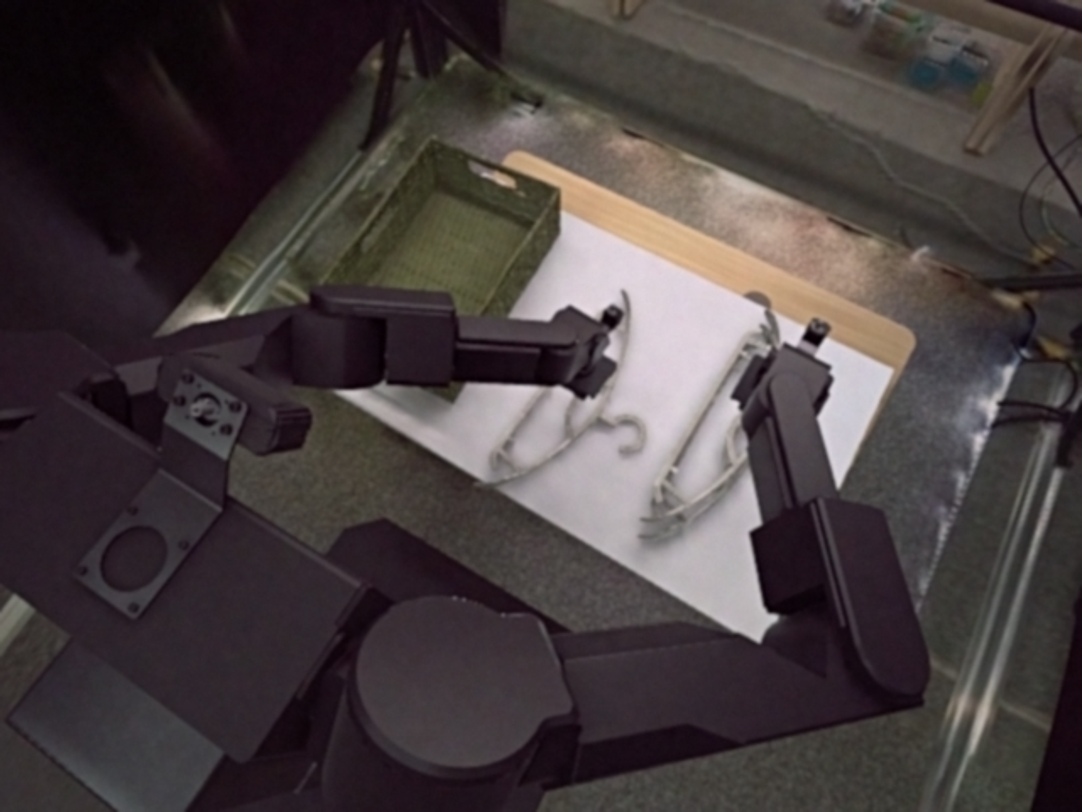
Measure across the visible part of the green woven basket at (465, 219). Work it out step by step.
Physical span ≈ 28.6 cm
Edges: (375, 209), (535, 273)
Apparent span = √((535 − 375)² + (273 − 209)²) = 172 px
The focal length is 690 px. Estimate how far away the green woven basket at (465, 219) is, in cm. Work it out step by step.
Depth = focal length × physical span ÷ apparent span = 690 × 28.6 ÷ 172 = 114.7 cm
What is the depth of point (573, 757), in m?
0.427
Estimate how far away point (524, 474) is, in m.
1.056
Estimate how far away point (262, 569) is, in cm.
41.4
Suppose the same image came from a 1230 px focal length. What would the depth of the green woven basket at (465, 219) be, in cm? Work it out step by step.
Depth = focal length × physical span ÷ apparent span = 1230 × 28.6 ÷ 172 = 204.5 cm
